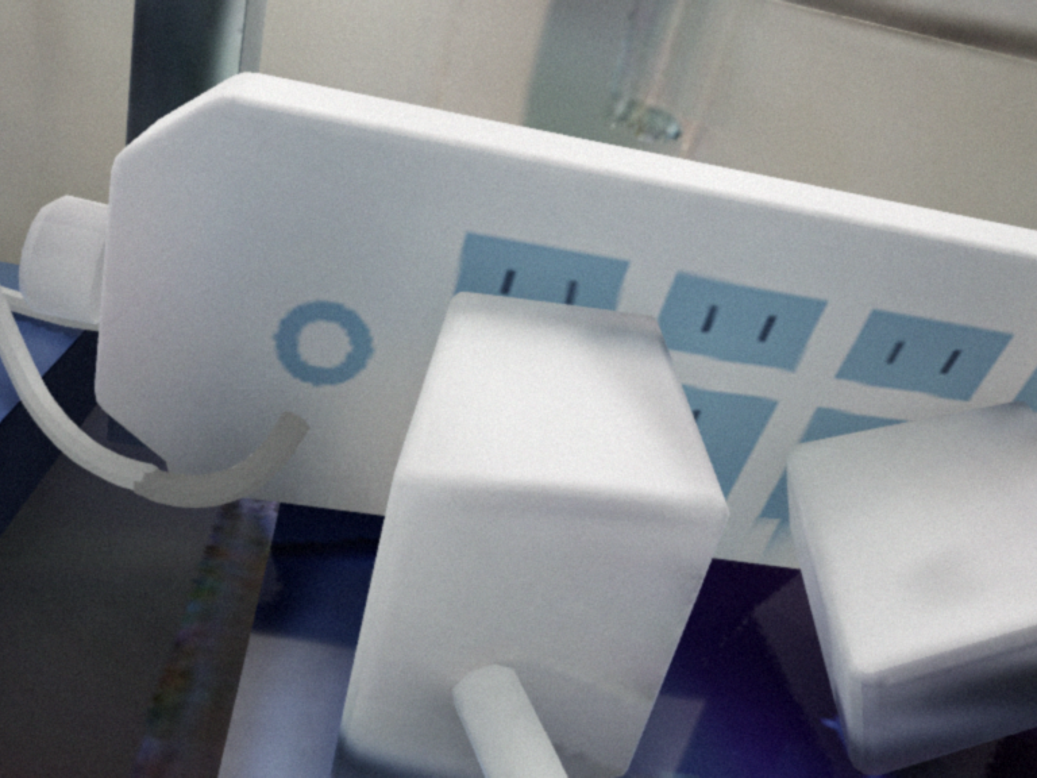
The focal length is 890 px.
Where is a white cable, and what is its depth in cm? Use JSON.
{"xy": [150, 480], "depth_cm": 16.9}
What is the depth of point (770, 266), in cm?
16.1
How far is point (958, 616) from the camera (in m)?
0.14
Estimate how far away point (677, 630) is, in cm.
11.9
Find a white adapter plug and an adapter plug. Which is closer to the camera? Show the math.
White adapter plug: pixel (509, 559), depth ≈ 10.7 cm
Adapter plug: pixel (952, 523), depth ≈ 15.5 cm
Depths: 10.7 < 15.5
Closer to the camera: white adapter plug
